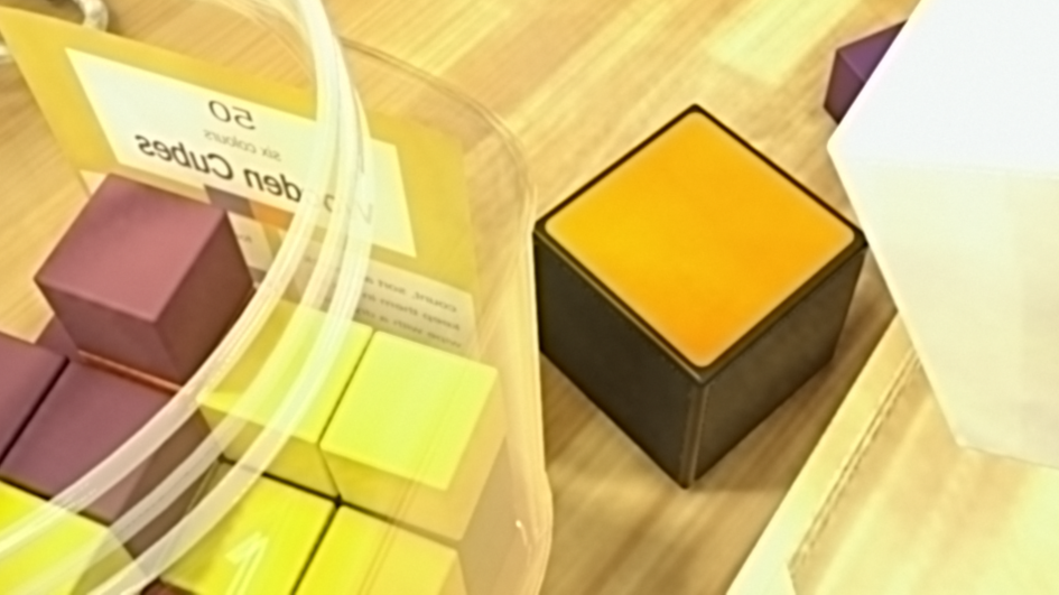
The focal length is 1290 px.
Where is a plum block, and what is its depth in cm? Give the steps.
Position in the image: (132, 307)
Endpoints: (67, 228), (229, 325)
Span in the image = sqrt((229 - 67)^2 + (325 - 228)^2) = 189 px
Physical span ≈ 3.4 cm
Depth = focal length * physical span / span in the image = 1290 * 3.4 / 189 = 23.2 cm
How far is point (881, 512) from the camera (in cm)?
29.6
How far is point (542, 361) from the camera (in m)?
0.326
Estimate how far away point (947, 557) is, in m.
0.289
